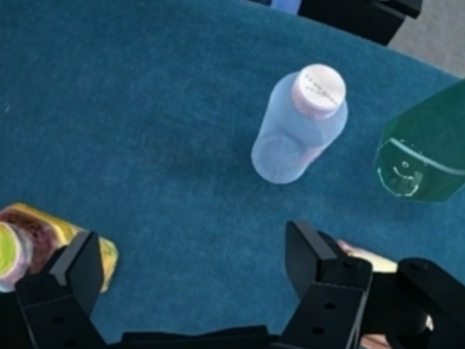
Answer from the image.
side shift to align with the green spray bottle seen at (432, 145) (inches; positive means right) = 7.4
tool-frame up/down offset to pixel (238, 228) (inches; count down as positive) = 3.0
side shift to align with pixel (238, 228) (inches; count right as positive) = 1.8
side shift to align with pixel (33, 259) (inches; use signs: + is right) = -3.7
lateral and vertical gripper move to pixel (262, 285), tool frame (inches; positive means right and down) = [2.7, 5.0]
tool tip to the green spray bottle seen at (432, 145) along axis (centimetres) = 12.9
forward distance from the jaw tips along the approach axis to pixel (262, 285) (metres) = 0.195
